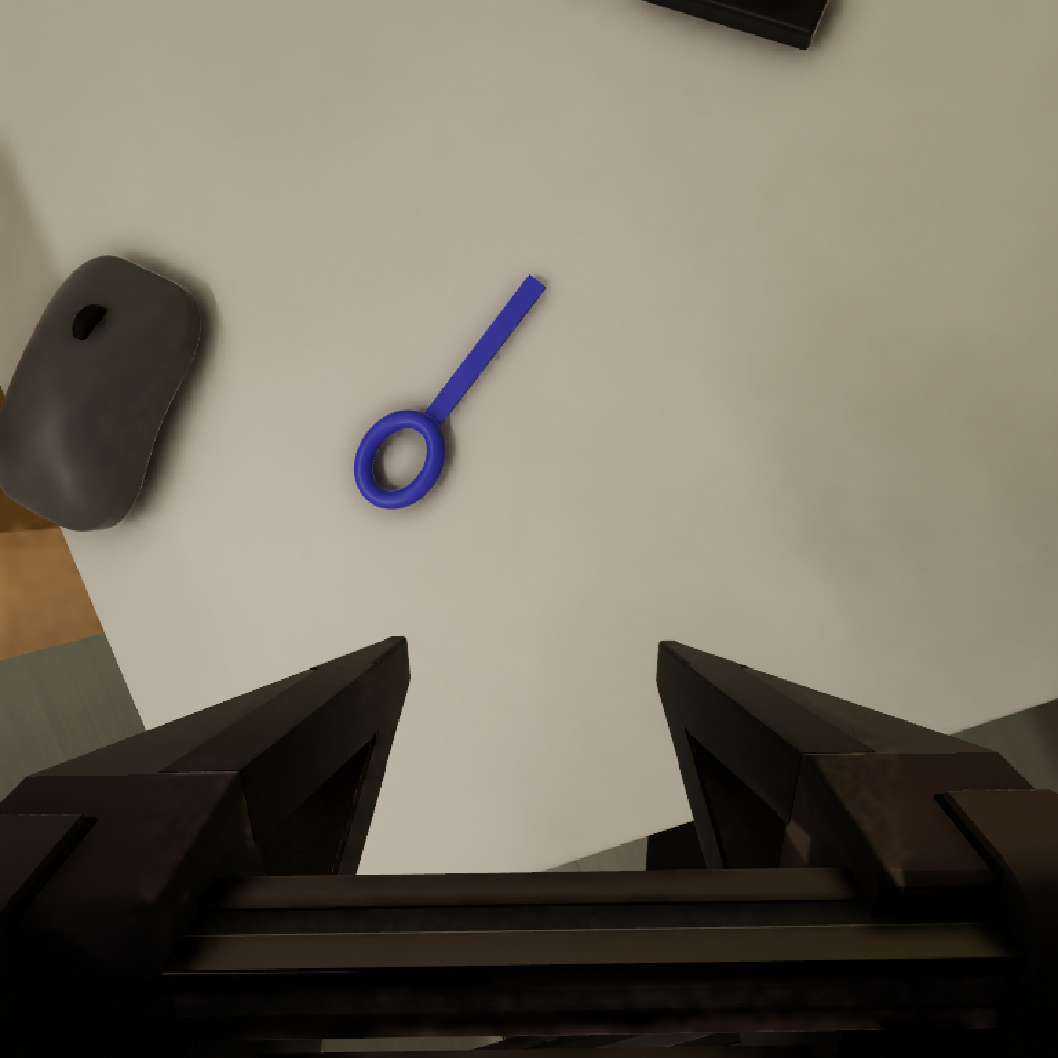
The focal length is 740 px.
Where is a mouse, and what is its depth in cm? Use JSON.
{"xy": [84, 338], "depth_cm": 29.7}
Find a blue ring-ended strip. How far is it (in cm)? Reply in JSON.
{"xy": [415, 418], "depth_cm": 29.8}
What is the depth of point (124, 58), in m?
0.32
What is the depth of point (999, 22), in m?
0.26
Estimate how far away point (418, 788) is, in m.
0.32
